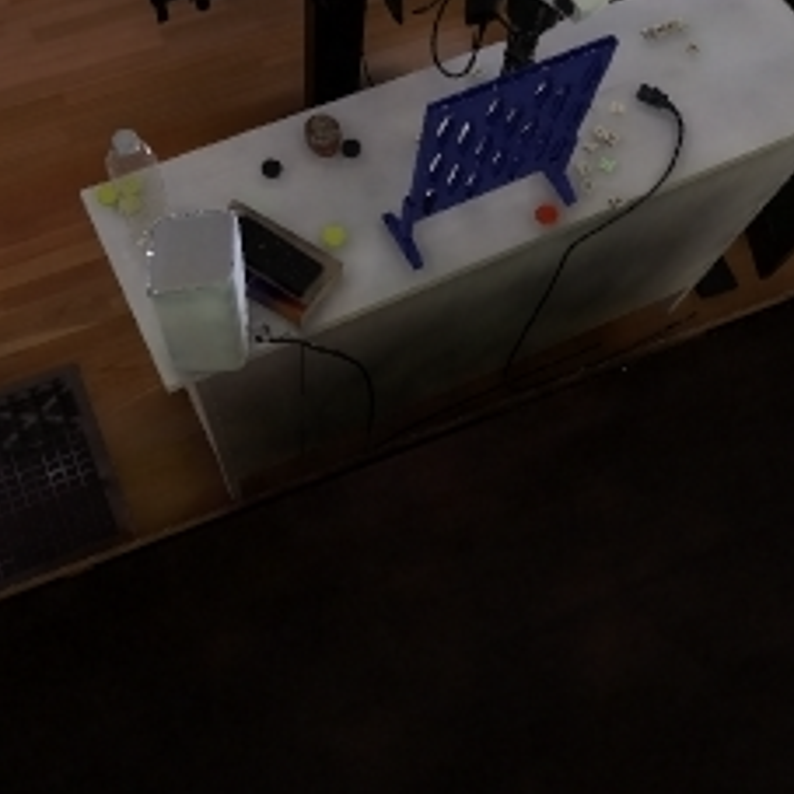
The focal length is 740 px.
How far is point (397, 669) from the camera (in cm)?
149.8
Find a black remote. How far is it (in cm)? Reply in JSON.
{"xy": [271, 250], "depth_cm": 101.2}
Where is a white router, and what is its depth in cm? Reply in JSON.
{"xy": [187, 316], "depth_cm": 87.1}
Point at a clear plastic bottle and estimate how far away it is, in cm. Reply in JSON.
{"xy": [145, 194], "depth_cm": 94.3}
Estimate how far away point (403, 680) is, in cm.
149.2
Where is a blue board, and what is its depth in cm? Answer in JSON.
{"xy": [575, 75], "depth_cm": 90.7}
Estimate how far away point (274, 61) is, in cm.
198.1
